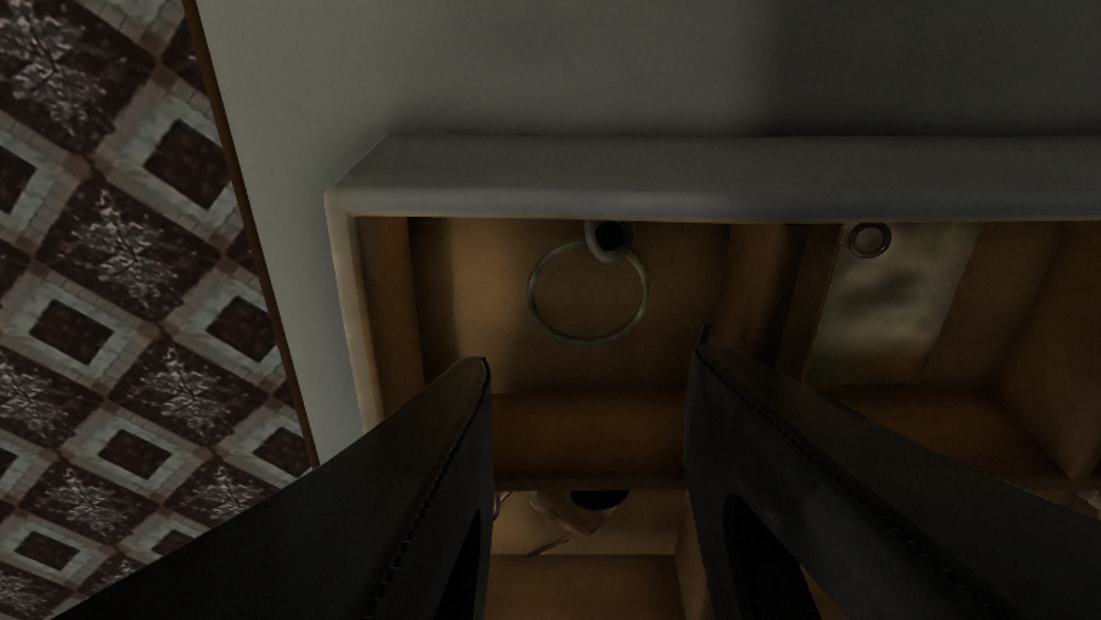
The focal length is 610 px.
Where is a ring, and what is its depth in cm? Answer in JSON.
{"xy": [601, 240], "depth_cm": 8.3}
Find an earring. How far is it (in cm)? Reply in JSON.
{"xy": [605, 504], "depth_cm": 10.6}
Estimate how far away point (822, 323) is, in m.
0.093
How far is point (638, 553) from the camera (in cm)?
12.4
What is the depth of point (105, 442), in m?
1.131
